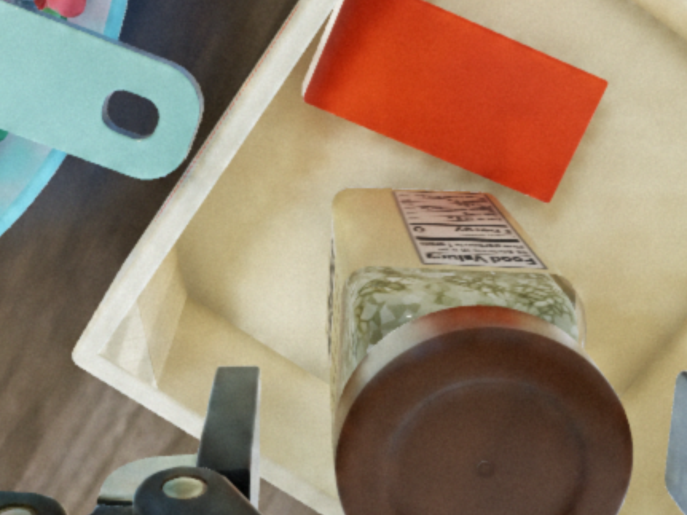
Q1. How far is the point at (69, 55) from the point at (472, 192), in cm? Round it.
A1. 11 centimeters.

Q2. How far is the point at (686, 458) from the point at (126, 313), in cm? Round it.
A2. 10 centimeters.

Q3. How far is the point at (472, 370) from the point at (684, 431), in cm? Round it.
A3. 4 centimeters.

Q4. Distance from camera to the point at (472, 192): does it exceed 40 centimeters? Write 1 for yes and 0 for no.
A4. 0

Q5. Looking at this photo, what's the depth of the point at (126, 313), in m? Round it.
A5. 0.19 meters.

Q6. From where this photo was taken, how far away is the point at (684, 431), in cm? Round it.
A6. 16 centimeters.

